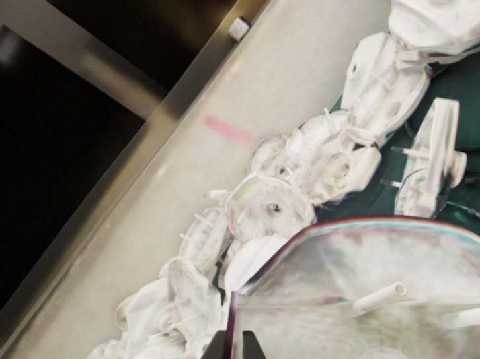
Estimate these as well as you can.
Along the camera's viewing axis, the white housing at x=432, y=169 is 23.5 centimeters out.
Judging by the wrist camera, the tool tip reaches alignment with the white housing at x=432, y=169 by moving up.
To center on the white housing at x=432, y=169, the arm must translate right.
